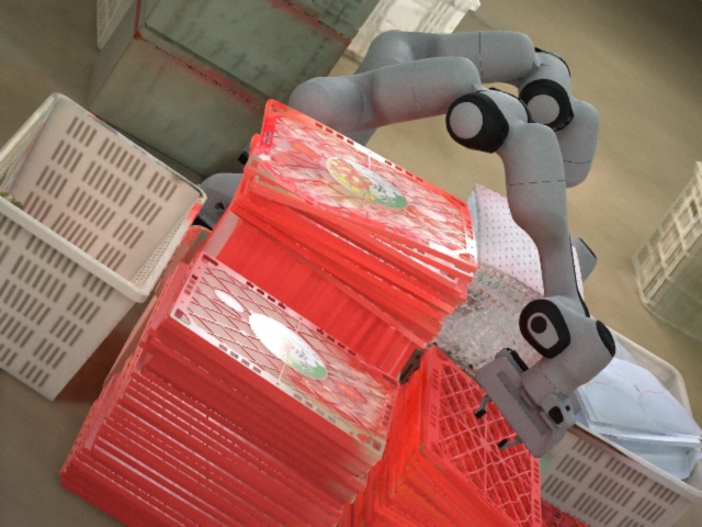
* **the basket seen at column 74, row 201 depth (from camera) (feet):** 15
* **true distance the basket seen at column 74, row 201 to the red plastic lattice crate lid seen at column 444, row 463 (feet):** 3
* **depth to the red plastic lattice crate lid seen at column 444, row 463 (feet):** 14
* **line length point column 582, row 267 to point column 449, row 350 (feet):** 2
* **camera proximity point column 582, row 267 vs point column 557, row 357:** point column 557, row 357
